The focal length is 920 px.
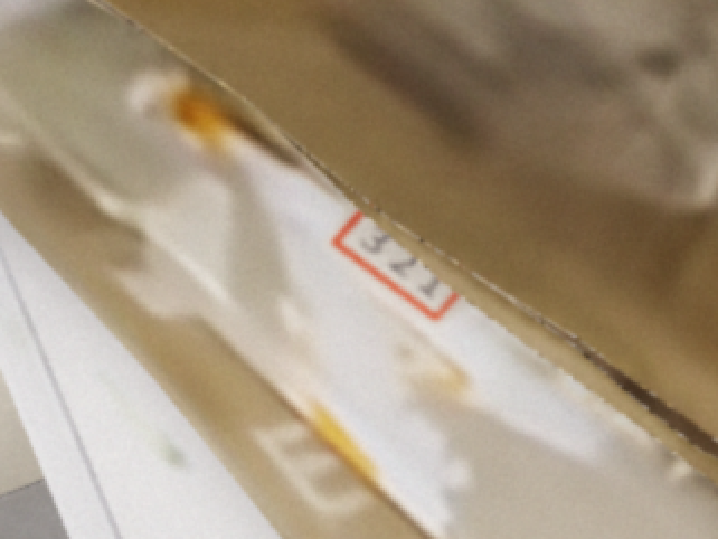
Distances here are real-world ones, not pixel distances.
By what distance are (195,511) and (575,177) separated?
154 millimetres

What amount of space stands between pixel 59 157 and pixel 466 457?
132 millimetres

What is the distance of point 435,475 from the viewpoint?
238mm

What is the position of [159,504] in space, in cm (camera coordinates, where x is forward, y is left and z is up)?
(27.7, 5.4, -6.6)

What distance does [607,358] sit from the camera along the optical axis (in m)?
0.188

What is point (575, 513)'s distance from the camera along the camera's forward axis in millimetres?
232

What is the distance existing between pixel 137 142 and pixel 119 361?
68mm

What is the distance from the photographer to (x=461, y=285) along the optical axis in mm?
226

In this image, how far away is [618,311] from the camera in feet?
0.616

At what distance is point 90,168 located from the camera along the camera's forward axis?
256 mm

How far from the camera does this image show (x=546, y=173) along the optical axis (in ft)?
0.609

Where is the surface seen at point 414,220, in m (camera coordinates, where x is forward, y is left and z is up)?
(0.192, -0.012, 0.010)

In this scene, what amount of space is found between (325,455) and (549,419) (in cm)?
5.8

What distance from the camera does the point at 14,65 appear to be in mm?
260

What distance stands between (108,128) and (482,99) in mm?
112

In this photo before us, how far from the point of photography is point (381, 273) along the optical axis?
0.792ft

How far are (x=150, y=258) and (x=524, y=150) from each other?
112 millimetres

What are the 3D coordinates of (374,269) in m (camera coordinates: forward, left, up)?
(0.242, -0.005, 0.000)
